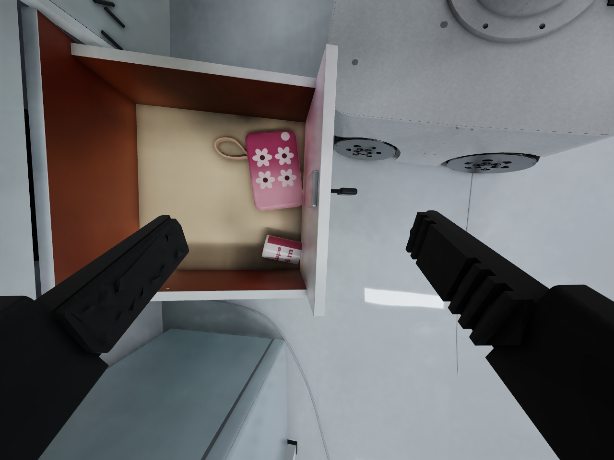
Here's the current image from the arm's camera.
1. Between the pink case at 266,161 and the spot at 281,295, what's closest to the camera?
A. the spot at 281,295
B. the pink case at 266,161
A
2. Where along the depth axis is the spot at 241,1, counting from the camera?
A. 748 millimetres
B. 1579 millimetres
C. 3331 millimetres
A
3. Please give distance of the pink case at 266,161 from the spot at 59,6.
A. 247 millimetres
B. 538 millimetres
A
4. Assess if the spot at 426,63 is at a larger distance from the camera than the spot at 59,6.
A. No
B. Yes
B
5. Find the distance between the spot at 508,222 and the camera.
A. 640 millimetres
B. 439 millimetres
A
